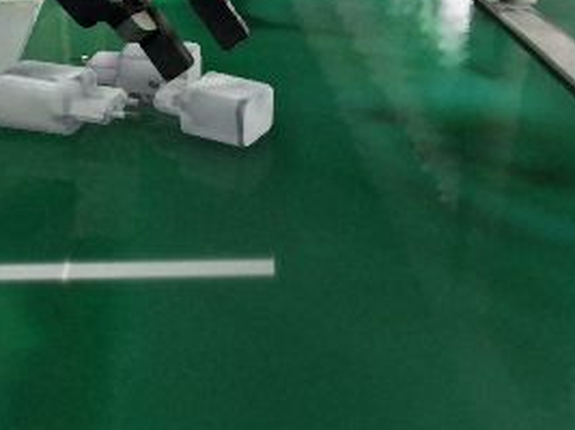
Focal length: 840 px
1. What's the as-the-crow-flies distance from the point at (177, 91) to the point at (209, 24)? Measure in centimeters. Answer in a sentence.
I'd say 4.7 cm.
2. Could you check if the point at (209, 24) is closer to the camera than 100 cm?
yes
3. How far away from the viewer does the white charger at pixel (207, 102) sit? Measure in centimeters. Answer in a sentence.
The white charger at pixel (207, 102) sits about 49.7 cm away.
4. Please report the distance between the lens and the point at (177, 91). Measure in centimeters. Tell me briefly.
51.9 cm or so.
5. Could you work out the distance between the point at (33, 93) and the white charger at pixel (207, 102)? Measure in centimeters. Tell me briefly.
Close to 9.5 cm.
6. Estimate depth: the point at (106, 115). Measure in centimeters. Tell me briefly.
About 50.5 cm.
